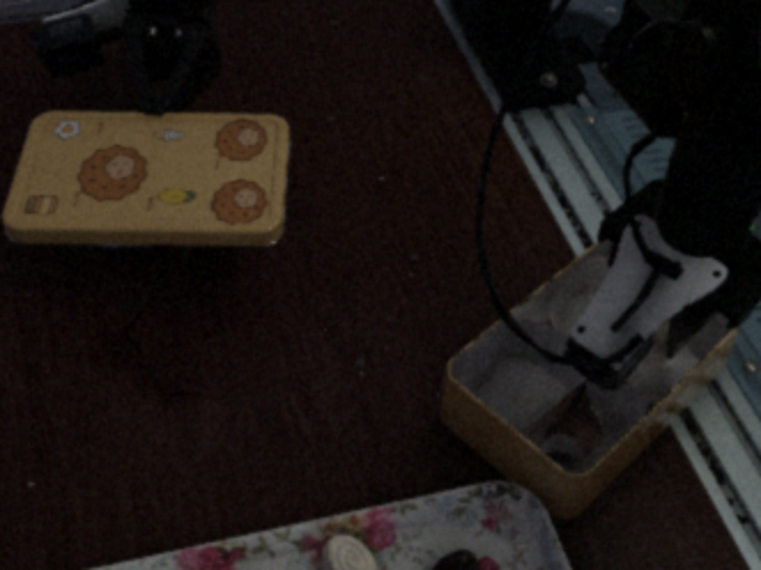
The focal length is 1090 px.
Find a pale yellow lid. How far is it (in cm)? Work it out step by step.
Pixel: (60, 198)
Endpoints: (14, 177), (287, 181)
Apparent size = sqrt((287 - 14)^2 + (181 - 177)^2) = 273 px
Physical size: about 19.3 cm
Depth = focal length * physical size / apparent size = 1090 * 19.3 / 273 = 77.1 cm
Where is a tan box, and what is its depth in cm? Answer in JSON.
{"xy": [463, 407], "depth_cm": 69.3}
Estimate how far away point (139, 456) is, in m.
0.697
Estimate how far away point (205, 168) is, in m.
0.781
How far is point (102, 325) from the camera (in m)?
0.775
